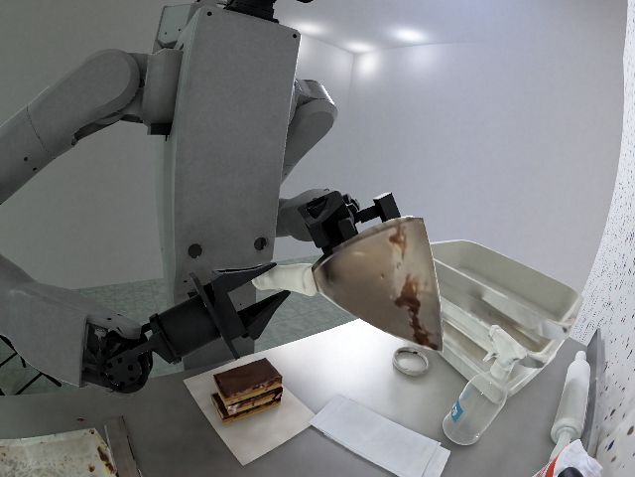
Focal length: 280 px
Question: Which lies at the greater depth: the long ruler at (121,444) or the white rolling pin at (571,395)? Use a full sentence.
Answer: Between the long ruler at (121,444) and the white rolling pin at (571,395), the object deeper in the scene is the white rolling pin.

Question: In this photo, does the chocolate bar at (260,379) lie less than 17 cm from the point the shot was taken from?
Answer: No

Question: What's the camera depth reading for the clear spray bottle at (487,403)? Use a full sentence.
Answer: Along the camera's viewing axis, the clear spray bottle at (487,403) is 33.2 cm out.

Question: Find the distance between the point at (166,52) and the camera. Use a full sentence.
Answer: From the lens, the point at (166,52) is about 35.3 cm away.

Question: I'm checking: the paper strip at (341,418) further than 100 cm from the camera?
Answer: No

